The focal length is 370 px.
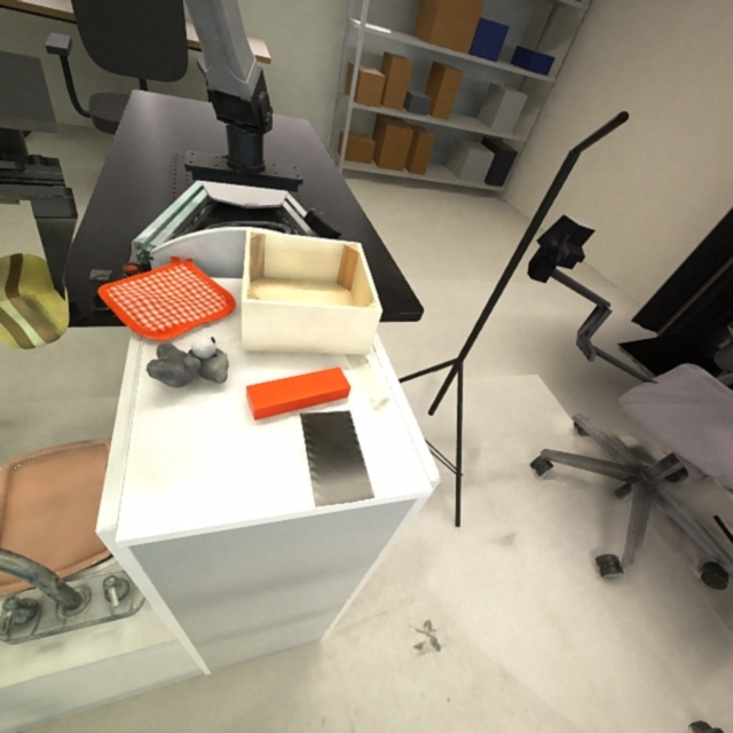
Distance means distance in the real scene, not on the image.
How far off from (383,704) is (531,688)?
381 millimetres

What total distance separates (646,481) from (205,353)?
1.505 meters

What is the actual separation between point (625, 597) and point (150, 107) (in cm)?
212.3

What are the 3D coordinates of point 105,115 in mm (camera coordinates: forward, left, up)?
(1659, 1161, 1120)

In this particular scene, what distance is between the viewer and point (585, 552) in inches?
47.54

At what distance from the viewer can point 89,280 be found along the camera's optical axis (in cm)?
57.7

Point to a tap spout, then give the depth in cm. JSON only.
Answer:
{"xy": [22, 566], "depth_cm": 39.5}

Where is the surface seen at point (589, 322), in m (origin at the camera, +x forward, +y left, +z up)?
(1.038, -0.621, 0.123)

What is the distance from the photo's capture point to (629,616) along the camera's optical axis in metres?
1.094

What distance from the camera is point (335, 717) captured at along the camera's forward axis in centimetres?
80.9

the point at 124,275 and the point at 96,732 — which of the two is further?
the point at 96,732

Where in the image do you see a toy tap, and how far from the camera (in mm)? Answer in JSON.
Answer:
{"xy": [25, 614], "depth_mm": 457}

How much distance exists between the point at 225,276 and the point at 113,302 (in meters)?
0.137

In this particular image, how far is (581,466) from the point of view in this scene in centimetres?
132.2

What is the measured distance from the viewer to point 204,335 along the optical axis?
37.7 cm

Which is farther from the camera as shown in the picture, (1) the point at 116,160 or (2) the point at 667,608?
(2) the point at 667,608

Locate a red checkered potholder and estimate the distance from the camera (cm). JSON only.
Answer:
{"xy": [173, 301], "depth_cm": 39.1}

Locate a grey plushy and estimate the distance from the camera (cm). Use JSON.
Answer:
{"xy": [215, 365], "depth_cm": 32.2}

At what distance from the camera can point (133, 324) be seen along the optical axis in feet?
1.165

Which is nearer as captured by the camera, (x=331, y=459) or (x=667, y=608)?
(x=331, y=459)

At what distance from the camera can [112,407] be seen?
121.2cm

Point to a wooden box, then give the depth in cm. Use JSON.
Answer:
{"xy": [324, 277], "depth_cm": 47.6}

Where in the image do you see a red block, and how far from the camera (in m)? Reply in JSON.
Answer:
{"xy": [312, 387], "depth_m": 0.339}
